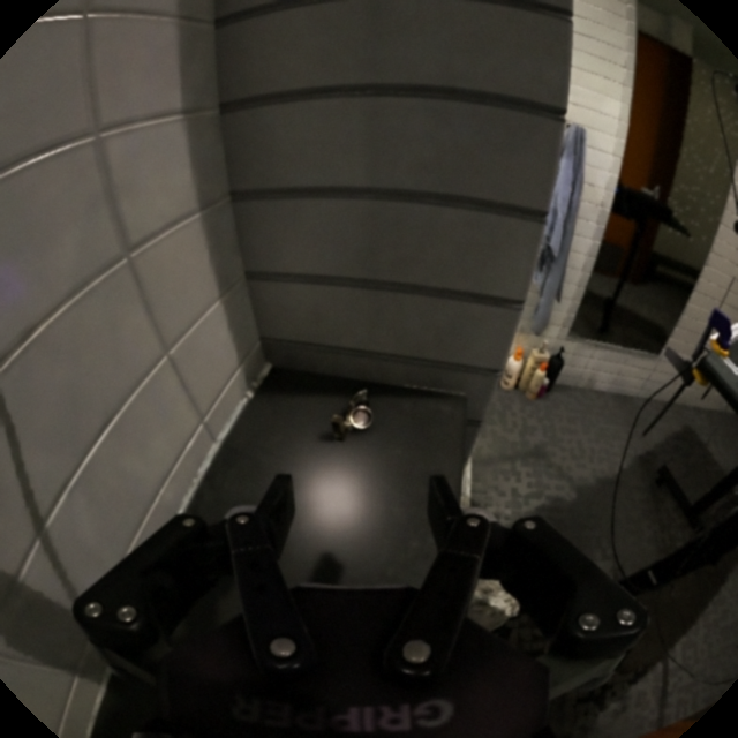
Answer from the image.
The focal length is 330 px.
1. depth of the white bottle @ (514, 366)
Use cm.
147 cm
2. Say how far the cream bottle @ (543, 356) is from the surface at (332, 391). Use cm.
137 cm
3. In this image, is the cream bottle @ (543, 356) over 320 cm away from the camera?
no
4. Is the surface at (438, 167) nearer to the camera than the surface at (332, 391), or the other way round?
the surface at (438, 167)
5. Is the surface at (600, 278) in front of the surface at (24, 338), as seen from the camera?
no
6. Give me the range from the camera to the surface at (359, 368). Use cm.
33 cm
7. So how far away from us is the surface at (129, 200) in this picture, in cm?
14 cm
